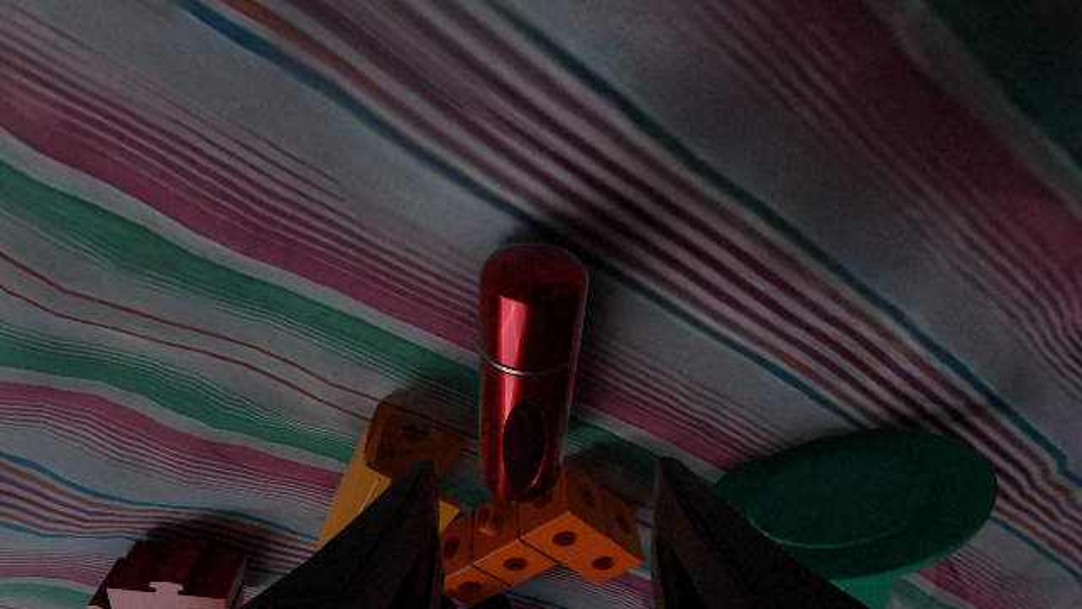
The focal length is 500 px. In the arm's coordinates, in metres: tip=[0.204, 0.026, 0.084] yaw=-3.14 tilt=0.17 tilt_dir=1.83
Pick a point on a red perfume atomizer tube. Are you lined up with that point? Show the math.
Red perfume atomizer tube: at (521, 327)
Spot straight below the gripper: (536, 405)
Offset right in the picture ≈ -0.003 m
Offset up in the picture ≈ 0.022 m
Picture right, in the arm's axes = (cos(yaw), sin(yaw)) = (cos(-3.14), sin(-3.14)) = (-1.000, -0.002)
Picture up, in the arm's axes = (-sin(yaw), cos(yaw)) = (0.002, -1.000)
Move = offset right · picture right + offset up · picture up = -0.003 · (-1.000, -0.002) + 0.022 · (0.002, -1.000) = (0.003, -0.022) m
New position = tip + move = (0.204, 0.026) + (0.003, -0.022) = (0.207, 0.004) m
Distance to move = √(0.003² + (-0.022)²) = 0.022 m
Lined up (within 0.02 m)? 0.022 ≥ 0.02, so no
